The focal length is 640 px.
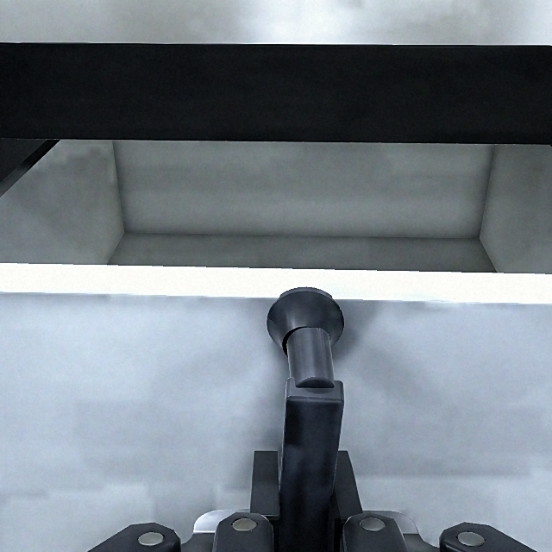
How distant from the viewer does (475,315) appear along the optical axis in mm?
160

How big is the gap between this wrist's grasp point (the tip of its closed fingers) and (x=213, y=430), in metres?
0.029

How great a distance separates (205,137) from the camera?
247 mm

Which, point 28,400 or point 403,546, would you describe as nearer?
point 403,546

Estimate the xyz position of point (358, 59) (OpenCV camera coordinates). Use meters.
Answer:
(0.030, -0.078, 0.231)

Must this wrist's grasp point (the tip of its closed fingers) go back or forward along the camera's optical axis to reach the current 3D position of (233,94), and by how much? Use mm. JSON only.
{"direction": "forward", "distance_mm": 61}

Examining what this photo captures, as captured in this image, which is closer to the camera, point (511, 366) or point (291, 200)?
point (511, 366)

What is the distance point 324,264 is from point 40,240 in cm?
20.7

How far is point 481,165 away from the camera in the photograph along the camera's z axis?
0.484 meters

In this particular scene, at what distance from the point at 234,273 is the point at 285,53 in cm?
10.1

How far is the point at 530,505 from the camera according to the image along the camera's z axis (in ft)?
0.632

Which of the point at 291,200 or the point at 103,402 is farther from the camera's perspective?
the point at 291,200

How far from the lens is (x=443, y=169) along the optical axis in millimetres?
487

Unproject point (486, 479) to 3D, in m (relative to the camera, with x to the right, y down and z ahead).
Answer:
(0.062, 0.060, 0.188)

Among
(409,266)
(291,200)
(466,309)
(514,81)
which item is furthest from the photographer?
(291,200)

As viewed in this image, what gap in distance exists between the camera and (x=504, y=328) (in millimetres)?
161

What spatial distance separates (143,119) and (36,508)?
14.2 centimetres

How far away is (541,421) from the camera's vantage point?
0.577ft

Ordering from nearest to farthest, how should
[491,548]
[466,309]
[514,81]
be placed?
1. [491,548]
2. [466,309]
3. [514,81]

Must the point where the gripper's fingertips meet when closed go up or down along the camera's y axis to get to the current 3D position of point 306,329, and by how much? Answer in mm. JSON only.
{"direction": "up", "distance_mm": 45}

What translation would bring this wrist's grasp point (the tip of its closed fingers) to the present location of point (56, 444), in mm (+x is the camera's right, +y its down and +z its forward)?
(-71, -8, 10)

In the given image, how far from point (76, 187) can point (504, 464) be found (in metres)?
0.318

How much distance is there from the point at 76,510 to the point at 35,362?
0.192 ft

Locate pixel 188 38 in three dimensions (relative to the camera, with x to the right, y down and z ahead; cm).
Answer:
(-3.3, -8.9, 24.0)

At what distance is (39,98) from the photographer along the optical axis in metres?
0.243

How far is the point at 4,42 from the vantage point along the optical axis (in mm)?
233

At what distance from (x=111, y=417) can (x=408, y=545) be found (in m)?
0.090
